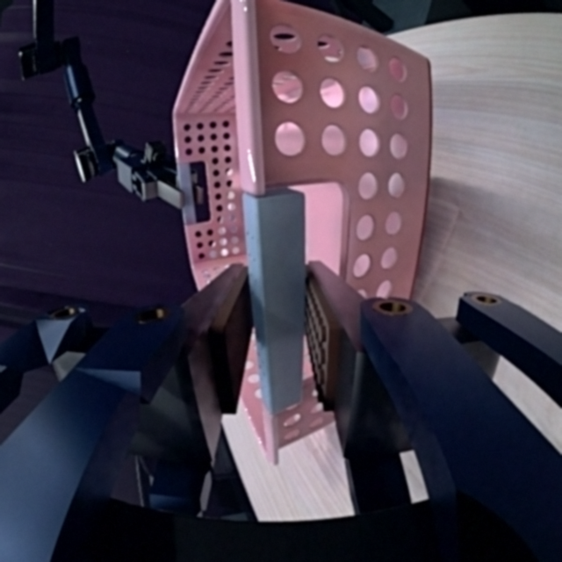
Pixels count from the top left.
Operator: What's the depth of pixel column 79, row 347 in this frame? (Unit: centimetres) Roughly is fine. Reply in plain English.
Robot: The distance between the camera and pixel column 79, row 347 comes out to 4 cm.
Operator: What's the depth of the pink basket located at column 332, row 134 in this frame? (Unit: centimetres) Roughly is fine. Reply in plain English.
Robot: The distance between the camera and the pink basket located at column 332, row 134 comes out to 15 cm.
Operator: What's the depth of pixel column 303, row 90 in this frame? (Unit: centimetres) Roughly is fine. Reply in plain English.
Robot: The distance between the camera and pixel column 303, row 90 comes out to 6 cm.
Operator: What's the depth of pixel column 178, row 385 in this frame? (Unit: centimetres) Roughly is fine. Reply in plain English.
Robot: The distance between the camera and pixel column 178, row 385 comes out to 4 cm.
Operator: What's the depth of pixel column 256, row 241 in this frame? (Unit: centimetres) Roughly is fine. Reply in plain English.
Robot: The distance between the camera and pixel column 256, row 241 comes out to 7 cm.
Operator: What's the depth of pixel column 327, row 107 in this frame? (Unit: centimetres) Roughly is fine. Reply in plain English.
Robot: The distance between the camera and pixel column 327, row 107 comes out to 7 cm.
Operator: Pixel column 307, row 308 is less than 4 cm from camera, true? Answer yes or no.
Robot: no
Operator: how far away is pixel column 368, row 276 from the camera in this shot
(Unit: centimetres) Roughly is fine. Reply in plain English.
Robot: In camera coordinates, pixel column 368, row 276 has a depth of 11 cm.
